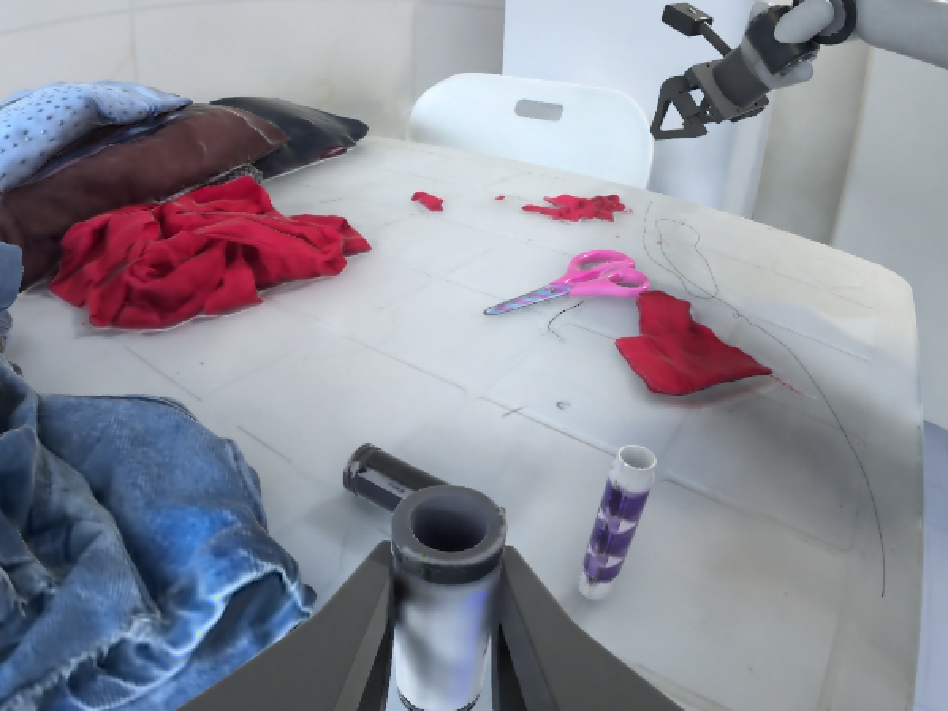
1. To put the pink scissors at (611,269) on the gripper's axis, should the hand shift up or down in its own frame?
down
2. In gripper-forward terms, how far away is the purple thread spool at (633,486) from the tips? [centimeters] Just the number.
4.4
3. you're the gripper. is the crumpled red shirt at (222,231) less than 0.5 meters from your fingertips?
Yes
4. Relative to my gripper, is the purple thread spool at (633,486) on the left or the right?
right
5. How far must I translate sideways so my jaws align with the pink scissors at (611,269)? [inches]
4.1 to the right
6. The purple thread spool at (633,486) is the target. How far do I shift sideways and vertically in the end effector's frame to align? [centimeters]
5.0 to the right, then 1.2 down
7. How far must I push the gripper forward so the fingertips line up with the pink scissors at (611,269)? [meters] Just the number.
0.299
